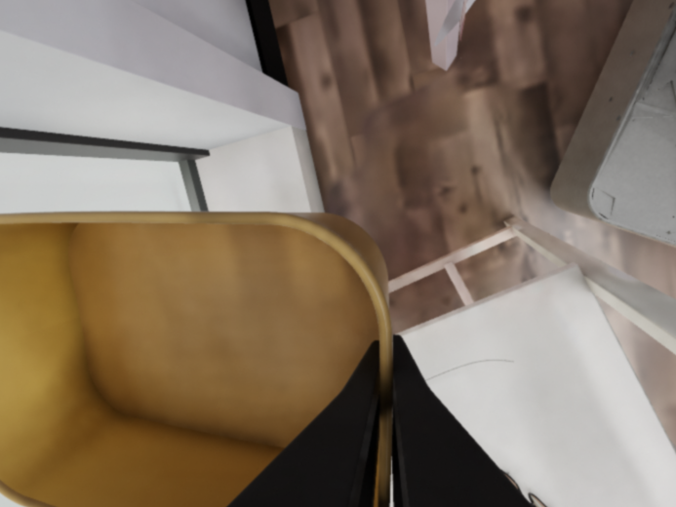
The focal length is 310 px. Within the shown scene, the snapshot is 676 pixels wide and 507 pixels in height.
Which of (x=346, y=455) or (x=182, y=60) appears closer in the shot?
(x=346, y=455)

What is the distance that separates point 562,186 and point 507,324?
0.381m

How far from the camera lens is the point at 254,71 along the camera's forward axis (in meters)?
0.641

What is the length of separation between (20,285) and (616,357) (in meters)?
0.503

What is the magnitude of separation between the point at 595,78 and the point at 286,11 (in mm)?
794

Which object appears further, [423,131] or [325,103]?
[325,103]

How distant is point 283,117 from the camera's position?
0.731 m

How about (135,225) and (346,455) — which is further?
(135,225)

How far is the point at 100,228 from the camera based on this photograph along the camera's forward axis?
0.503 feet

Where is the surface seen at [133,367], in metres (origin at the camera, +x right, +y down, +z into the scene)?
(-0.094, 0.051, 0.170)

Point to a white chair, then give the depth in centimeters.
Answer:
[540, 382], 36.6 centimeters

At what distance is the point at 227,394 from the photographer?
153 millimetres

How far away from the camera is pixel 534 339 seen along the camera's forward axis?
1.166 ft

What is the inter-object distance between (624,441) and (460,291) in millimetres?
390

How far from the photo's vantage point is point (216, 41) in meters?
0.600

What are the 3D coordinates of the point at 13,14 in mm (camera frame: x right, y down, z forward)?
(-294, -227, 302)

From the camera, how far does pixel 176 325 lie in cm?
15.3

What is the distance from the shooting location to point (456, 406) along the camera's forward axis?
1.354ft
